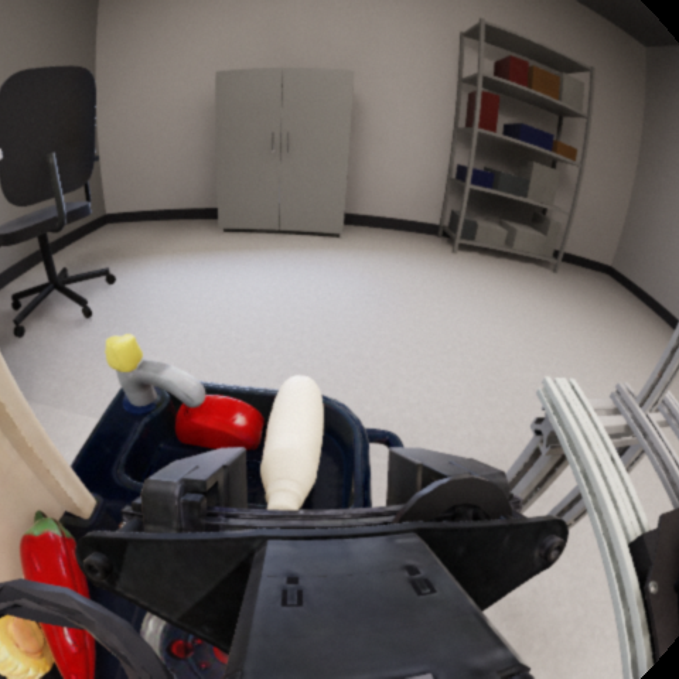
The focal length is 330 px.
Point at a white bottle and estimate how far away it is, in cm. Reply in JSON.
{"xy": [282, 487], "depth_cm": 13.5}
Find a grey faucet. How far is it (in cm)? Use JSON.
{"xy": [136, 368], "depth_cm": 18.8}
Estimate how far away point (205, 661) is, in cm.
8.6
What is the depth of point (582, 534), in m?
0.533
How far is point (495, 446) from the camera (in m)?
0.811
